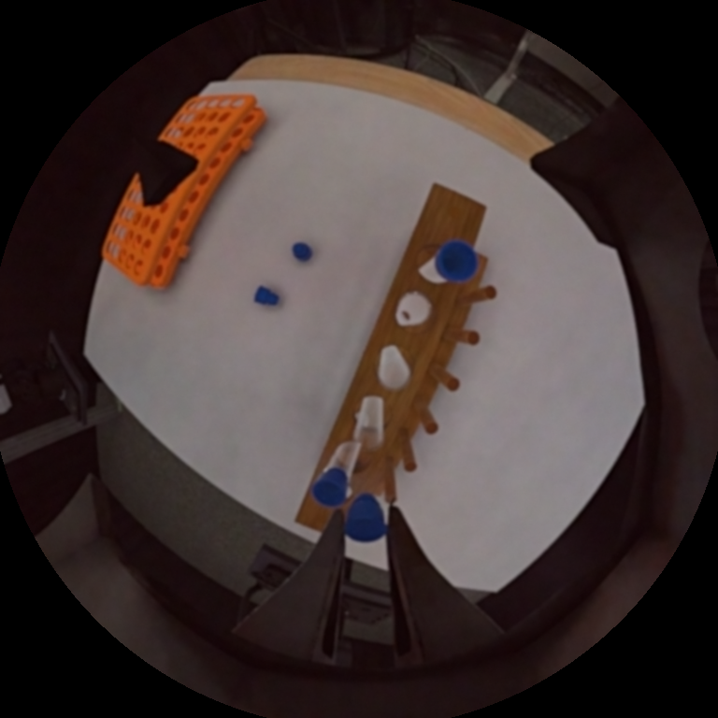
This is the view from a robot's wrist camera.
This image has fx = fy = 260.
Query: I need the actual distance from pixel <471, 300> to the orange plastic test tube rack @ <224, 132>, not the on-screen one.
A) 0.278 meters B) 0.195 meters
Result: A) 0.278 meters
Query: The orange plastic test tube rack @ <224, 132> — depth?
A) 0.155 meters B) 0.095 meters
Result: A) 0.155 meters
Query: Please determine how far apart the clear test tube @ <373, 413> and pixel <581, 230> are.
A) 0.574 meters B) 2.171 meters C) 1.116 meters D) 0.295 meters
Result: D) 0.295 meters
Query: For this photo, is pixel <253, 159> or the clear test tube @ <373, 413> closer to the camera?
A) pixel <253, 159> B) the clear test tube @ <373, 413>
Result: B) the clear test tube @ <373, 413>
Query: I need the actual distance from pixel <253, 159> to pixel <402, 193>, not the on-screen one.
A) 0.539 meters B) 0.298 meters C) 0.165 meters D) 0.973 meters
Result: C) 0.165 meters
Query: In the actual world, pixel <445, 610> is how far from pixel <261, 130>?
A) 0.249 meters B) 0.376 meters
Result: B) 0.376 meters
